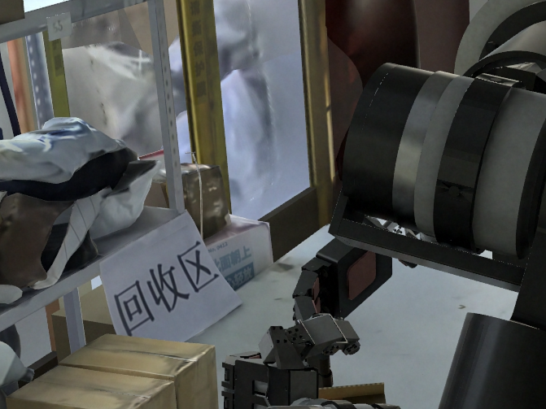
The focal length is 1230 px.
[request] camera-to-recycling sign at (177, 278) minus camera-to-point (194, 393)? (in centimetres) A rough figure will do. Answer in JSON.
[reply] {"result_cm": 47}
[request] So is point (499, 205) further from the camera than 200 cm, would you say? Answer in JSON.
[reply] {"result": false}
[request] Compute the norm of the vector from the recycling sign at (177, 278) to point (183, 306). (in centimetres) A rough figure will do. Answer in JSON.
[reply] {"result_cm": 5}
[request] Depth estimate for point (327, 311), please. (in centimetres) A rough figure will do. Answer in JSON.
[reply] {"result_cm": 174}
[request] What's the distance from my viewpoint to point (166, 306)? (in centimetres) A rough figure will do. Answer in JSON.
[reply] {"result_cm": 220}
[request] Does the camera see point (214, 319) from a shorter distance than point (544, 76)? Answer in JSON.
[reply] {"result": false}
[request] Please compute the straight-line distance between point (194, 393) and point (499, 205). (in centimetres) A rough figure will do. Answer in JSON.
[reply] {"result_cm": 97}
